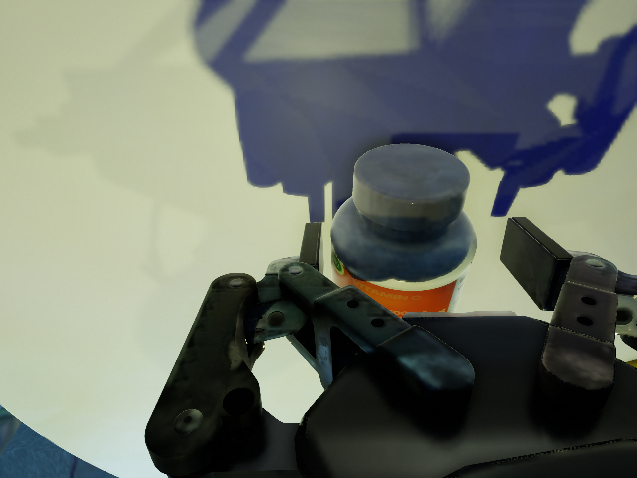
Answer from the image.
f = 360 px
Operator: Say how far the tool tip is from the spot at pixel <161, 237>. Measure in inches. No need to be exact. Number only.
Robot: 5
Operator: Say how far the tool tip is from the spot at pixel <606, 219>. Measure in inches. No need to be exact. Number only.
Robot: 4
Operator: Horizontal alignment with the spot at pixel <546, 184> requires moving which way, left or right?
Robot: right
